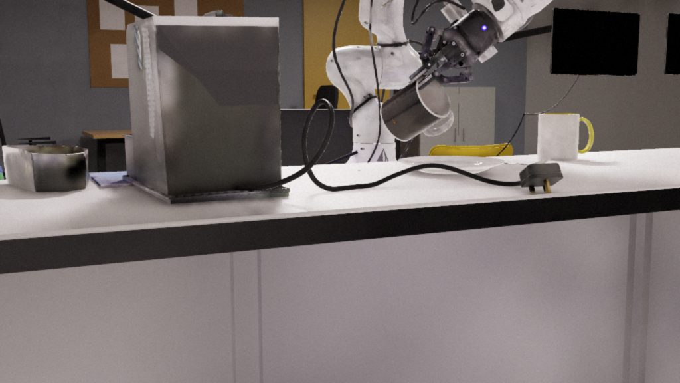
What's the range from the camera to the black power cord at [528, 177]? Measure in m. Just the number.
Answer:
1.038
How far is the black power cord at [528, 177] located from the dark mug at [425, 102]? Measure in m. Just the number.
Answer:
0.440
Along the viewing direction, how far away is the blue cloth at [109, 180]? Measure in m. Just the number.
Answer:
1.185
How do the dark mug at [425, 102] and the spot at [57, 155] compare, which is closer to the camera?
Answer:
spot at [57, 155]
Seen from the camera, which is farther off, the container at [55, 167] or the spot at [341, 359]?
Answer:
container at [55, 167]
